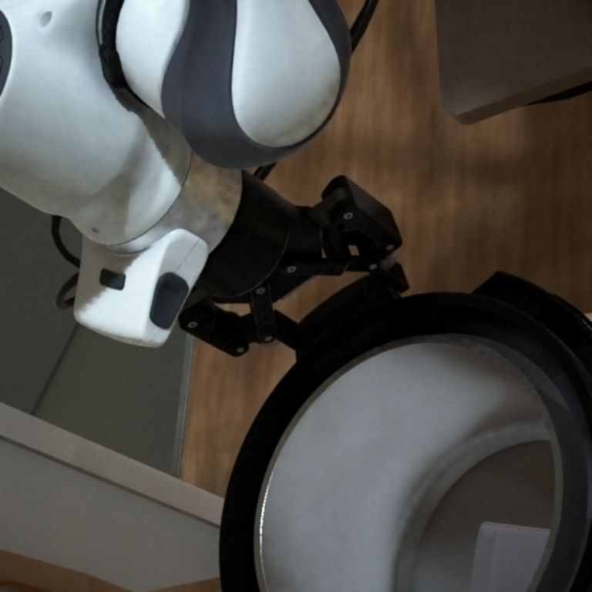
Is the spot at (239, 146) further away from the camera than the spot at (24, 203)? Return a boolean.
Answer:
False
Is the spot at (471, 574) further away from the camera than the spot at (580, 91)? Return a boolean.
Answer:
False
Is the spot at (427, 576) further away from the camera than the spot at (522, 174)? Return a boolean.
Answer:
False
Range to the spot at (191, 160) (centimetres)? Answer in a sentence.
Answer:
Relative to the camera, the spot at (191, 160) sits at a depth of 91.5 centimeters.
